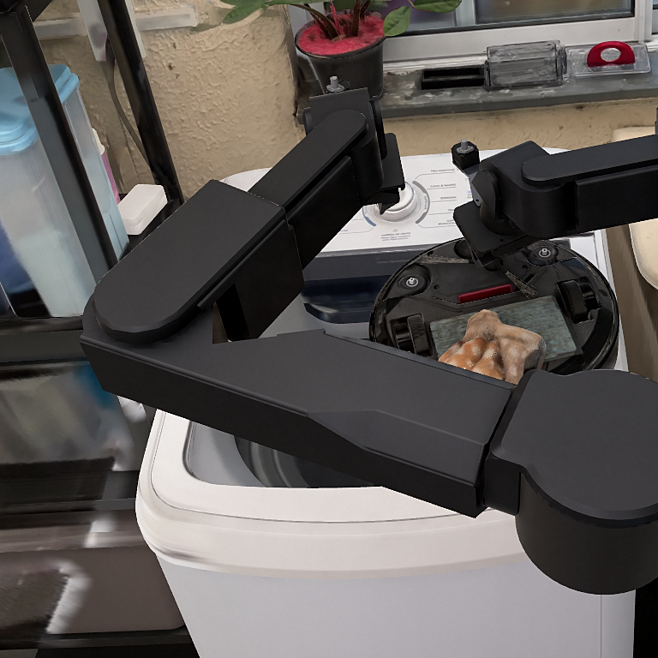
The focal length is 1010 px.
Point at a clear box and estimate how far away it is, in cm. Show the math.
Pixel: (511, 69)
Opposite edges: (484, 70), (567, 62)
Size in the image = sqrt((567 - 484)**2 + (70 - 62)**2) = 83 px
True size ~ 12.3 cm
Depth = focal length * true size / size in the image = 1010 * 12.3 / 83 = 149.7 cm
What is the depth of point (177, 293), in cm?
75.6
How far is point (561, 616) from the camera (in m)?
1.196
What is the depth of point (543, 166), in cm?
102.7
